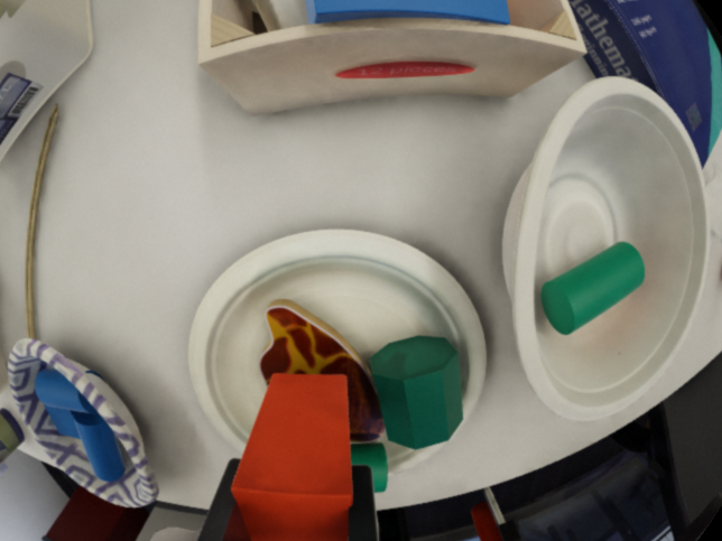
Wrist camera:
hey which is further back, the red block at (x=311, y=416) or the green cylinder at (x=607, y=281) green cylinder
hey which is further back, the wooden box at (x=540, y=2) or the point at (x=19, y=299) point at (x=19, y=299)
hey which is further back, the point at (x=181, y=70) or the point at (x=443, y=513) point at (x=443, y=513)
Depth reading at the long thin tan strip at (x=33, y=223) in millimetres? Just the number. 120
